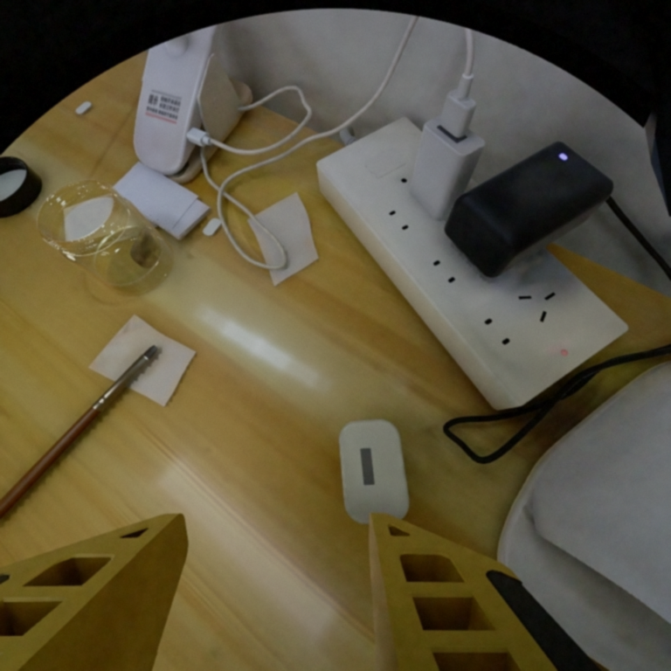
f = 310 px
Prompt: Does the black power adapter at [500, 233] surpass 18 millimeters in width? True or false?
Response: True

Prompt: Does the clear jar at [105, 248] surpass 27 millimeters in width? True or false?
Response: True

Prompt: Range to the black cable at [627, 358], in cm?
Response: ~16.1 centimeters

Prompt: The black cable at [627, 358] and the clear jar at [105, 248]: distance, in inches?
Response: ~11.1 inches

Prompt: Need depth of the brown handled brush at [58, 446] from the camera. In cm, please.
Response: ~17.3 centimeters

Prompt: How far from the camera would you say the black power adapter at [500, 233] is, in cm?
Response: ~14.0 centimeters

